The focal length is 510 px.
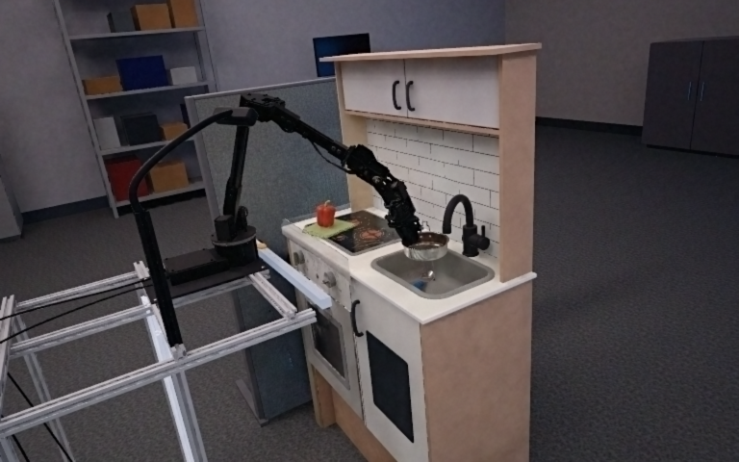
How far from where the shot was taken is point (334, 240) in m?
1.28

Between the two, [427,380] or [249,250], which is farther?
[249,250]

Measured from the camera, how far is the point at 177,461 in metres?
1.56

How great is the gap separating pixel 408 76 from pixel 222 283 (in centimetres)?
59.4

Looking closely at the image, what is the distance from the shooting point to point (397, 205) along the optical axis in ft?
3.40

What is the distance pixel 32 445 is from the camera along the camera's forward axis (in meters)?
1.69

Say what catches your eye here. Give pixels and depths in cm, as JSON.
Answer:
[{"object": "green folded cloth", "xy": [341, 224], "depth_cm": 137.0}, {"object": "silver pot", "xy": [431, 246], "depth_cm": 108.8}]

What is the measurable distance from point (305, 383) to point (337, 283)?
0.68 m

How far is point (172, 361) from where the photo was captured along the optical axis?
82.9 cm

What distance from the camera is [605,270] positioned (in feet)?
8.11

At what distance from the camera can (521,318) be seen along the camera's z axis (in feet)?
3.44

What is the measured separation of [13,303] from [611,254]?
8.298 ft

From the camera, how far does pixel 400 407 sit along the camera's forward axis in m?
1.07

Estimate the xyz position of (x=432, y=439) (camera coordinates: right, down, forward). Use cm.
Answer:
(12.3, 40.7, 100.2)

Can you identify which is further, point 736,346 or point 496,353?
point 736,346

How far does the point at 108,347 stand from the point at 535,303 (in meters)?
1.87

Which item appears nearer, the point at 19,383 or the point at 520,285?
the point at 520,285

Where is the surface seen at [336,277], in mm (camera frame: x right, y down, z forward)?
(-78, 110, 1203)
